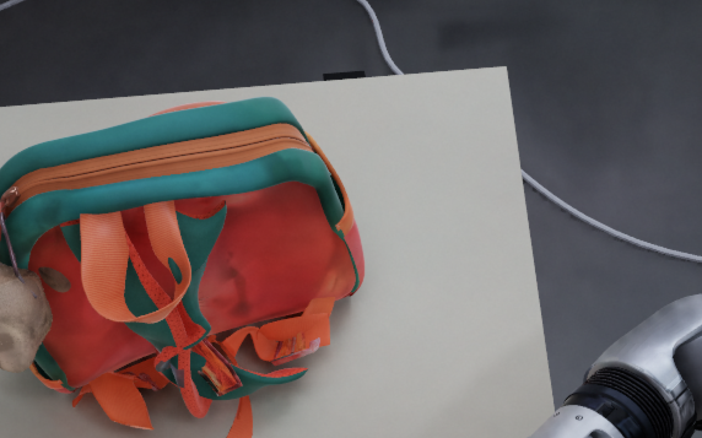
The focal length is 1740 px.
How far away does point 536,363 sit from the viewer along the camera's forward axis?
1205 millimetres

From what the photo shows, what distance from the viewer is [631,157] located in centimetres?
217.6

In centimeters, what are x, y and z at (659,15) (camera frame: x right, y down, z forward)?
(40.7, -26.9, 229.2)

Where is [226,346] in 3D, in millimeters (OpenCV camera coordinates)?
(-85, 87, 1190)

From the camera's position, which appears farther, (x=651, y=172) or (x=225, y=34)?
(x=225, y=34)

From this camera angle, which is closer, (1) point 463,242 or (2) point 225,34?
(1) point 463,242

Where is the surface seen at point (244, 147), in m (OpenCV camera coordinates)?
(-0.063, -0.042, 1.028)

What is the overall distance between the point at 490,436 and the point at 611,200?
100.7 cm

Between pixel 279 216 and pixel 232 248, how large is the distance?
0.116 feet

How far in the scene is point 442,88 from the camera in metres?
1.333

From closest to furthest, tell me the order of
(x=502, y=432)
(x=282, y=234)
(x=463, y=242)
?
(x=282, y=234) < (x=502, y=432) < (x=463, y=242)

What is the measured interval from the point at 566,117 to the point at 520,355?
1.040 m

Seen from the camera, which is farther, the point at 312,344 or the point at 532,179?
the point at 532,179

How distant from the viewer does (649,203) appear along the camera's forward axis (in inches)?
84.24

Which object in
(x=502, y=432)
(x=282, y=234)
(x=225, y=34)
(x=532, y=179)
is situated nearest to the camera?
(x=282, y=234)

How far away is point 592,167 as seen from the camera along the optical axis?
2171 mm

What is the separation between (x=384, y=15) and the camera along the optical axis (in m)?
2.312

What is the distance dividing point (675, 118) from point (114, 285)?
1.320m

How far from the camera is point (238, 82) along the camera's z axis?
2264 mm

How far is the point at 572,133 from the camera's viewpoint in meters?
2.200

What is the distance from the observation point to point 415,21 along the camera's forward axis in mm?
2305

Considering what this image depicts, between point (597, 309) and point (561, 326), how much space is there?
49 mm

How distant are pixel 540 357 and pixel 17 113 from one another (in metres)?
0.445
